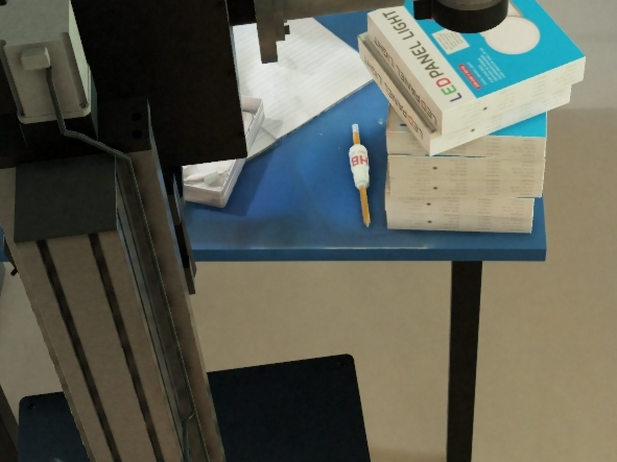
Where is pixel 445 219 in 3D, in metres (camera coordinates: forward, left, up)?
(1.629, -0.165, 0.014)

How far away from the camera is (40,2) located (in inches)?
40.54

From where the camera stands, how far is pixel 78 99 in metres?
1.060

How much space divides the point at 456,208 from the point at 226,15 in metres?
0.540

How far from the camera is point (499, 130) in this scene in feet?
4.903

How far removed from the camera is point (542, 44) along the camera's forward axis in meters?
1.471

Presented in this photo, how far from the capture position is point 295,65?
1.842m

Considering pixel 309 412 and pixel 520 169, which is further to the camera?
pixel 309 412

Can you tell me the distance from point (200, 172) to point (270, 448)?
450 mm

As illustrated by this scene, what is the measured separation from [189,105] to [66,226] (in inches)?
8.92

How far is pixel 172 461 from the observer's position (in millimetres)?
1320

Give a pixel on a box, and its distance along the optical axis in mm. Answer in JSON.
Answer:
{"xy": [477, 225], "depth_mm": 1633}

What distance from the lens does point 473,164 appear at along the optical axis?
153.1 centimetres

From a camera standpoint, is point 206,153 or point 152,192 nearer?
point 152,192

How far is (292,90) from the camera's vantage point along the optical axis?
1811 mm

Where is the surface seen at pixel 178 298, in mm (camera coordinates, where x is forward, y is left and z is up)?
(1253, 121, -63)

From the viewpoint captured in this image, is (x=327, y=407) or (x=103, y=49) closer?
(x=103, y=49)

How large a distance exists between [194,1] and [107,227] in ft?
0.720

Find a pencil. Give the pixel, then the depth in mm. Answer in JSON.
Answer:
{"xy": [362, 161], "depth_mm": 1699}
